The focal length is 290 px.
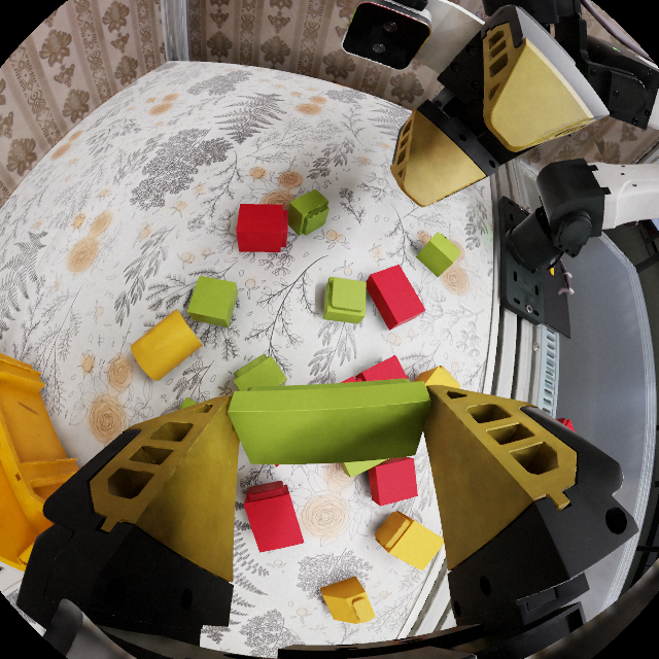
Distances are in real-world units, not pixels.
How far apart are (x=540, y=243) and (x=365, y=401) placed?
1.056ft

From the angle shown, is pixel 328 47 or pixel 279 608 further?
pixel 328 47

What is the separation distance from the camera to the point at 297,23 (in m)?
0.327

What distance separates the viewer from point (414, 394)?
0.087 meters

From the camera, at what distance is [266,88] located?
0.357 metres

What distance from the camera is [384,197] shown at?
0.308m

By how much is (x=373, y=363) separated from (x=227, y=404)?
0.169 metres

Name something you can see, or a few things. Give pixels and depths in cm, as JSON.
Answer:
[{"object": "red toy brick", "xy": [385, 480], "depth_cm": 18.9}, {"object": "green toy brick", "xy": [296, 416], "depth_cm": 8.6}, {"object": "yellow-orange toy block", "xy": [157, 356], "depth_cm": 18.2}]

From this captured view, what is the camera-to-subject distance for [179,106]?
0.312 m

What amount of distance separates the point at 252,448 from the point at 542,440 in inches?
3.53

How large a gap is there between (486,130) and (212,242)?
24.2 centimetres

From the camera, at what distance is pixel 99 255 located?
222 mm

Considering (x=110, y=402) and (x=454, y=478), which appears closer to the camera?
(x=454, y=478)

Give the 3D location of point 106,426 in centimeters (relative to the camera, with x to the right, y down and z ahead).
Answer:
(-18.3, 8.0, 18.0)

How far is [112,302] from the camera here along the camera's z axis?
0.212m

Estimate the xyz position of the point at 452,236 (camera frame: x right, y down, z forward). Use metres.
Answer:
(0.145, -0.110, 0.310)

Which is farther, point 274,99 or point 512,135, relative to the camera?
point 274,99

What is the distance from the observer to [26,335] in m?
0.179
